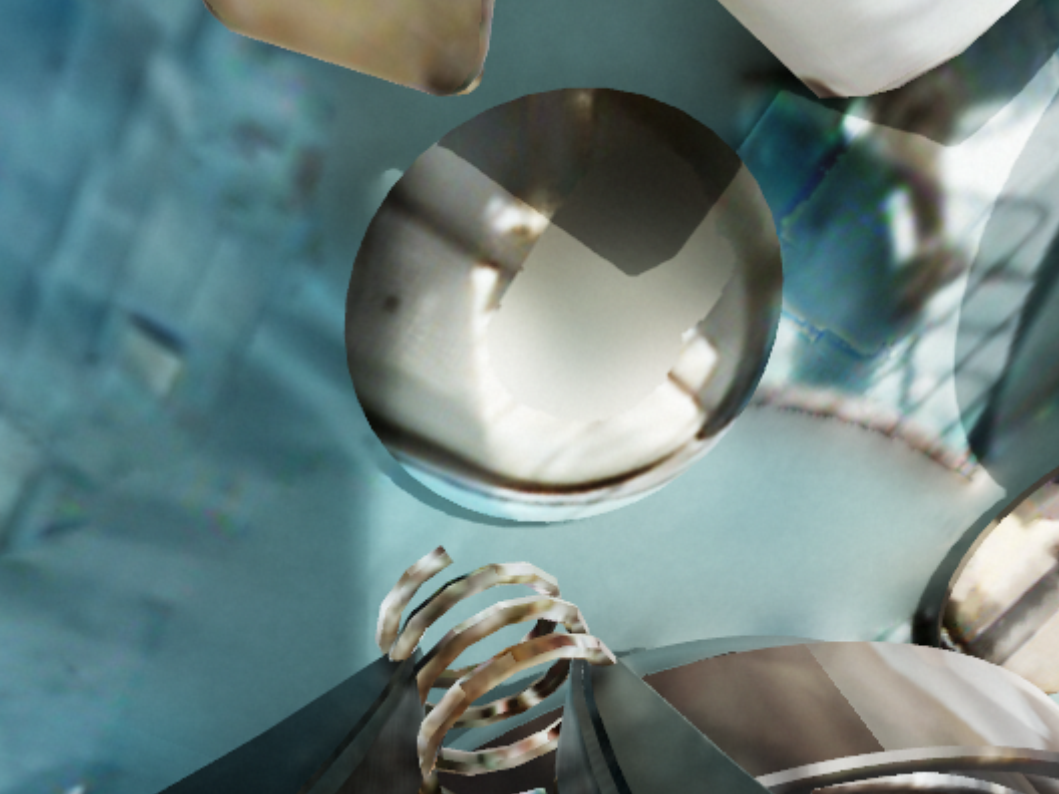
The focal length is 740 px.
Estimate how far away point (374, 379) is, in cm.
11.0
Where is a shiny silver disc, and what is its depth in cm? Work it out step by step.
Pixel: (572, 385)
Opposite edges: (345, 304), (782, 304)
Span in pixels = 782 - 345 = 437 px
Physical span ≈ 6.7 cm
Depth = focal length * physical span / span in pixels = 740 * 6.7 / 437 = 11.3 cm
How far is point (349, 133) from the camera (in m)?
0.097
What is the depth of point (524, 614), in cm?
6.5
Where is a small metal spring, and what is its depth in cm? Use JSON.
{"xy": [536, 608], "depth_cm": 6.6}
